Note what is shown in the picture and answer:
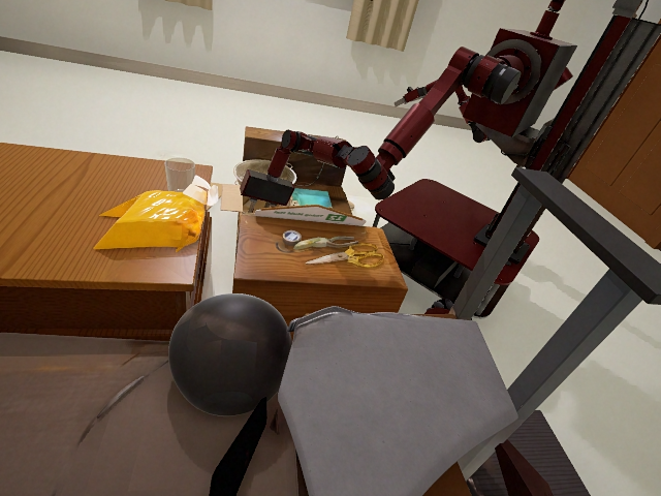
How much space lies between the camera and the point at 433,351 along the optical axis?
75.9cm

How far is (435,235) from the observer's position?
4.833ft

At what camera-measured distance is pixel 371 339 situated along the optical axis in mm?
729

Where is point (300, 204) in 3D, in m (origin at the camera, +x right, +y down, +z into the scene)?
(-0.123, -0.178, 1.515)

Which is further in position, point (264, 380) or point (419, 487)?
point (264, 380)

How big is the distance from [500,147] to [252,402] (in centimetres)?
116.5

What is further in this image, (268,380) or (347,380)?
(268,380)

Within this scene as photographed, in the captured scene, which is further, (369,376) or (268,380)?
(268,380)

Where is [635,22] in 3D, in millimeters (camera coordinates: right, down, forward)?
(829, -613, 1017)

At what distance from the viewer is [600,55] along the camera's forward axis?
1064 mm

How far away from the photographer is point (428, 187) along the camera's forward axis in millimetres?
1801

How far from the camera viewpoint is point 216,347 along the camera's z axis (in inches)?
27.01

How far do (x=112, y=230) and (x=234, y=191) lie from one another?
19.73 inches

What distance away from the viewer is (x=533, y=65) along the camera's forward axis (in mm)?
1071

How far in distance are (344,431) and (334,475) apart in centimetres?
6.5

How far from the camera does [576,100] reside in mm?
1136
